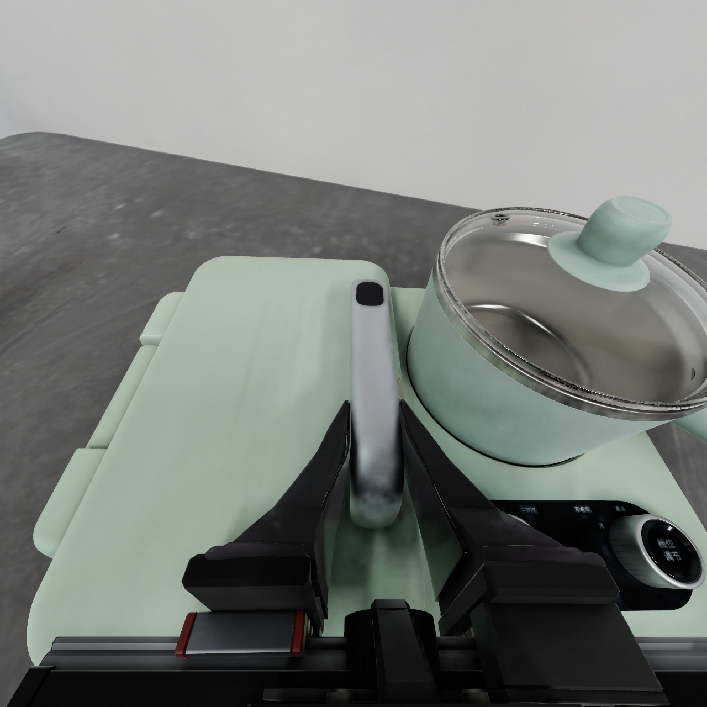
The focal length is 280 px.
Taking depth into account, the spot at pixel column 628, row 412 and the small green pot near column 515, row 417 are 4.3 cm apart.
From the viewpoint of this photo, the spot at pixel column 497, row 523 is 7.8 cm away.
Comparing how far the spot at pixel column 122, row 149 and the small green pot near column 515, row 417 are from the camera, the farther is the spot at pixel column 122, row 149.
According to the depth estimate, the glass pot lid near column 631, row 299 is 13.3 cm from the camera.
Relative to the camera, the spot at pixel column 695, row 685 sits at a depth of 6.4 cm.
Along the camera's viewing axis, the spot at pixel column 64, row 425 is 24.1 cm out.
